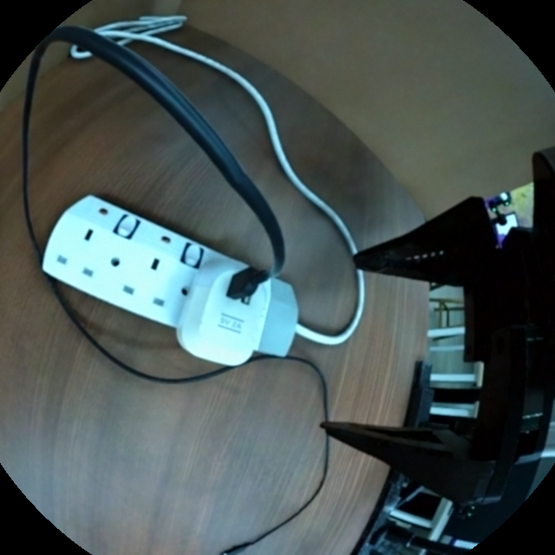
Estimate the camera's range to the spot at pixel 473,140. (Unit: cm) 29.2 centimeters.
Estimate the distance from the camera to the black plug seen at 250,281. (Unit: cm) 10.9 centimeters.
dist the white charger adapter seen at 205,327 to the black charger cable seen at 170,102 in cm? 11.4 centimeters.
Would you say the black charger cable seen at 170,102 sits under 1 centimeter away from the camera? No.
Which is farther out, the white power strip seen at 156,287 or the spot at pixel 402,162? The spot at pixel 402,162.
Could you work out the distance between the black plug seen at 250,281 and the white power strip seen at 156,287 in cm? 7.5 centimeters.
